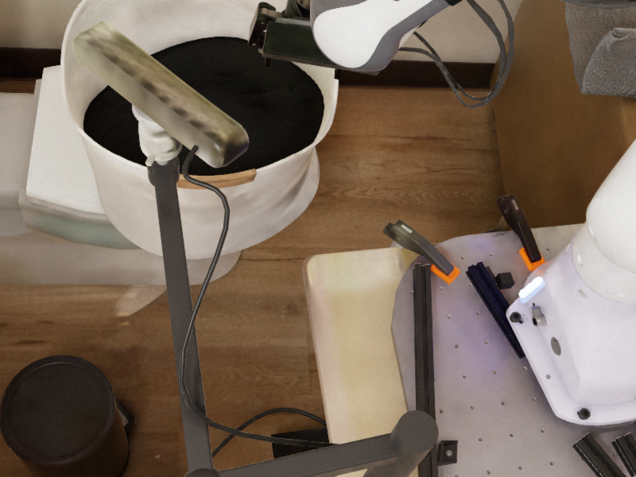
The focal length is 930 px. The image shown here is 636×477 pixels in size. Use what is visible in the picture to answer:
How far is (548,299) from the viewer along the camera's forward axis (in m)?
1.117

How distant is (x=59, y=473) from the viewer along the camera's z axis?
163.9cm

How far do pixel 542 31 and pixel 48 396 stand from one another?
121.6 cm

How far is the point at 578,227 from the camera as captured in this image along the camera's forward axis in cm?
129.1

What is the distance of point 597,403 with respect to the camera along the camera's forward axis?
112.1 cm

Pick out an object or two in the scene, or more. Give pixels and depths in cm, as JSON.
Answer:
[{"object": "black pedal bin", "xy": [57, 416], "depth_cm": 161.9}]

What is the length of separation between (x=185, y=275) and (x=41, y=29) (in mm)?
1528

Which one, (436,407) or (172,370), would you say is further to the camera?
(172,370)

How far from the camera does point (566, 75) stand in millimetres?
1789

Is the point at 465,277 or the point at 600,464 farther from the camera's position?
the point at 465,277

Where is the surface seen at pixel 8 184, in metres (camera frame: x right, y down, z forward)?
(-0.571, -0.100, 1.700)

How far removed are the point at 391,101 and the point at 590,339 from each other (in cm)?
137.8

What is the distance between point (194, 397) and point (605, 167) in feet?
3.477

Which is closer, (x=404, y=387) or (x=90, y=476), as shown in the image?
(x=404, y=387)

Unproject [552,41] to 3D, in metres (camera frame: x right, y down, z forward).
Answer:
(0.470, -0.394, 1.867)

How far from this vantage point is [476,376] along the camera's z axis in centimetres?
117.3

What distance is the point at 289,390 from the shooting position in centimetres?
198.9

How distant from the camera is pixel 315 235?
216.9 cm
